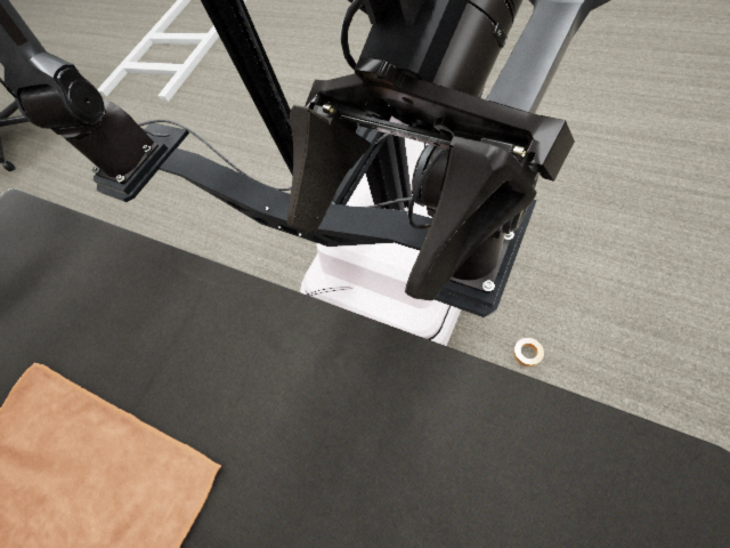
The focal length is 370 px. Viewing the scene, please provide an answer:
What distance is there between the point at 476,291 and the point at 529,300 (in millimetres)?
888

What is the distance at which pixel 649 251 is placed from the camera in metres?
1.203

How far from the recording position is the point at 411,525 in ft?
1.189

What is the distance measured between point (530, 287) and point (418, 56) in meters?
1.190

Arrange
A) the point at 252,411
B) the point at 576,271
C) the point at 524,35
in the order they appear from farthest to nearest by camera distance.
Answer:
the point at 576,271
the point at 252,411
the point at 524,35

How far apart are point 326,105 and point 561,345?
1.134 m

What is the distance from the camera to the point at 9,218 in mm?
706

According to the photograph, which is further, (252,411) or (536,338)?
(536,338)

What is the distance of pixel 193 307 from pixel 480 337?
90.4 cm

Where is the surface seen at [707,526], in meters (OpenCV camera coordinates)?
(0.295, 0.218, 0.322)

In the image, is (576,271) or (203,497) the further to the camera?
(576,271)

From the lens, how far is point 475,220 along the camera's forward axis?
18.3 centimetres

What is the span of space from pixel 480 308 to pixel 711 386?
3.356ft

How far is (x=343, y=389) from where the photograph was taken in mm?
436

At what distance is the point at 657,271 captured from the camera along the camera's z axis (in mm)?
1170

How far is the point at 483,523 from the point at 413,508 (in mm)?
66

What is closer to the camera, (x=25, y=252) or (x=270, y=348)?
(x=270, y=348)

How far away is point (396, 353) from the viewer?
444mm

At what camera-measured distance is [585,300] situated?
3.838 feet

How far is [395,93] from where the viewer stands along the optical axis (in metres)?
0.175

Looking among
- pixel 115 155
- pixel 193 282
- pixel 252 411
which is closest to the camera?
pixel 252 411

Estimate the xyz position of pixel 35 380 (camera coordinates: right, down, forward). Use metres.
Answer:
(-0.456, 0.148, 0.517)

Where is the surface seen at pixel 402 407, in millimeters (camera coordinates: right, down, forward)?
(41, 148, 415)
